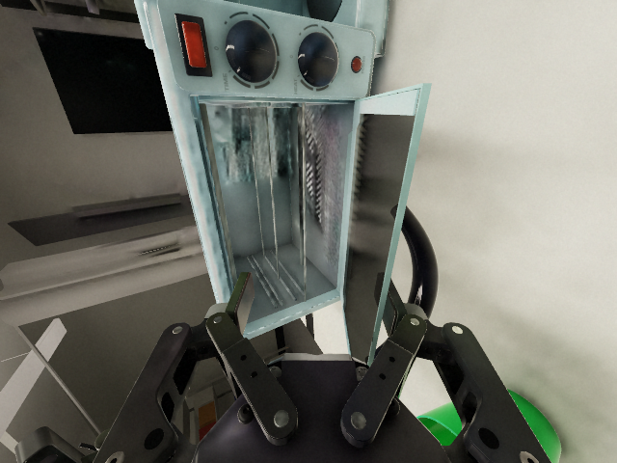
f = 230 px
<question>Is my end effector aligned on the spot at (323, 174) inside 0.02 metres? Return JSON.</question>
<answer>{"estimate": false}</answer>
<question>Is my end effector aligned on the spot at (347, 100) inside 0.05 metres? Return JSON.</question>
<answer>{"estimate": false}</answer>
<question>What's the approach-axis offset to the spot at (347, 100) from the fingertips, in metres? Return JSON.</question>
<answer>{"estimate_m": 0.117}</answer>
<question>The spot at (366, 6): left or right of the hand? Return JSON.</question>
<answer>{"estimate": "right"}</answer>
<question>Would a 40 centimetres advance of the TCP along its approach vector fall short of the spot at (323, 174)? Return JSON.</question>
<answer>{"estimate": false}</answer>
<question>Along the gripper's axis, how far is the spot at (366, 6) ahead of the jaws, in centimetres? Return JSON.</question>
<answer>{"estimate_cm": 12.2}</answer>
